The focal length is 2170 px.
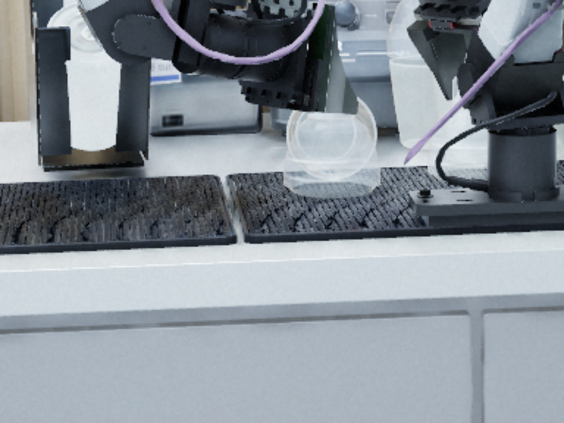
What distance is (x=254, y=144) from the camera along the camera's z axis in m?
2.417

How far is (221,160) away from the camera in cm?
232.4

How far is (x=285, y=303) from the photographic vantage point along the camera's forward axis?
1860 millimetres

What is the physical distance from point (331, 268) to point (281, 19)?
0.814ft

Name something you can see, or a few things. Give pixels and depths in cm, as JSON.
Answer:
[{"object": "black bar mat", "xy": [80, 228], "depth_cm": 196.2}, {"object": "clear cup", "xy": [331, 165], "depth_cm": 205.3}]

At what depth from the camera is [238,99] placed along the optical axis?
247.0 cm

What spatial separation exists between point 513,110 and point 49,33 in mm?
483

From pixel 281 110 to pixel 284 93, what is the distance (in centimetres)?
42.2

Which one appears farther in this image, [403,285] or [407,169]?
[407,169]

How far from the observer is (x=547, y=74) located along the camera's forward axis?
192.3 cm

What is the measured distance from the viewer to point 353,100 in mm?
2066

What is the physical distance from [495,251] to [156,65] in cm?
70.8

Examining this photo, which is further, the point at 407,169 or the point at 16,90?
the point at 16,90

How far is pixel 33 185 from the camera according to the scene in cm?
216.8

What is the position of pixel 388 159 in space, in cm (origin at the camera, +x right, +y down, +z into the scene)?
(11.3, -5.5, 230.6)

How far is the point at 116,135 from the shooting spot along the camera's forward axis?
2273mm

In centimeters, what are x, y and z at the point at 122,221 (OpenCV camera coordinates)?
(-14.6, 0.9, 199.0)

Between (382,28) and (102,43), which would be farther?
(382,28)
